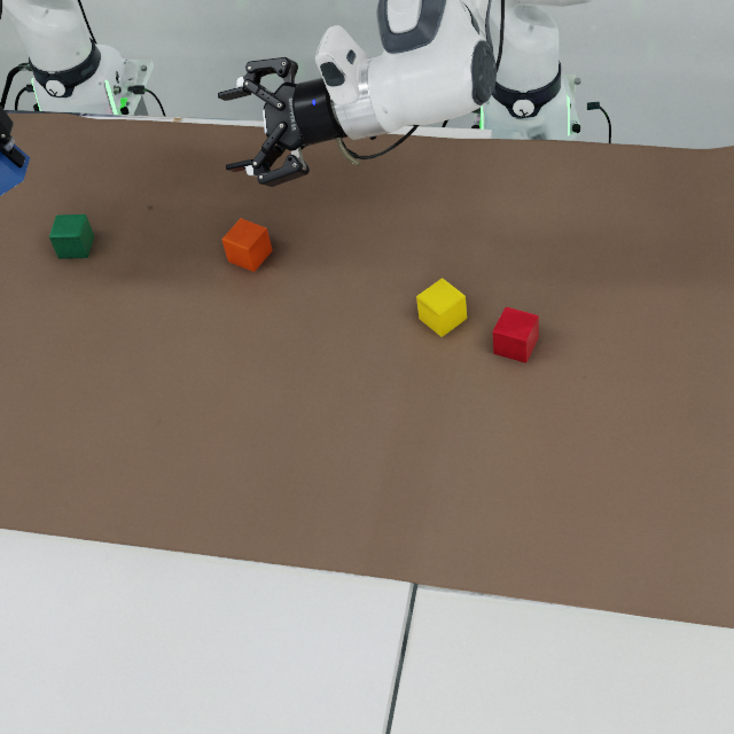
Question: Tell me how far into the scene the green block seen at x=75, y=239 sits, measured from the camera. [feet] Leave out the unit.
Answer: 6.1

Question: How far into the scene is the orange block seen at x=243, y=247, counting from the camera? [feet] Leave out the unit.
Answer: 5.9

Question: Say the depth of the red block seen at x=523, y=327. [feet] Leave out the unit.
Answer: 5.4

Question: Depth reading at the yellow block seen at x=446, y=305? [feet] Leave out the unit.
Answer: 5.5

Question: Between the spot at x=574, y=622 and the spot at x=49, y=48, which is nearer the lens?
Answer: spot at x=574, y=622

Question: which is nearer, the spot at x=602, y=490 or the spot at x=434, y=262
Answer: spot at x=602, y=490

